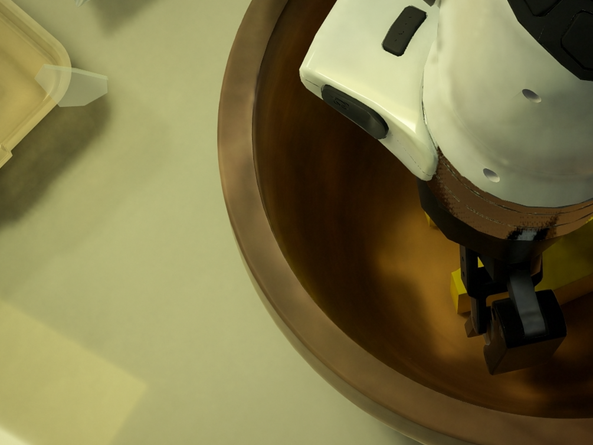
What's the camera depth reading for the spot at (21, 295)?

952 millimetres.

Which one is more distant from the lens: the spot at (417, 102) or the spot at (149, 164)?

The spot at (149, 164).

How far away from the viewer does the spot at (462, 208) sit?

700 millimetres.

If you stretched a string from the spot at (462, 208) straight to the spot at (417, 102), how long would it be?

44 millimetres.

Using depth, how far is the spot at (149, 164) from the spot at (21, 295)?

96 millimetres.

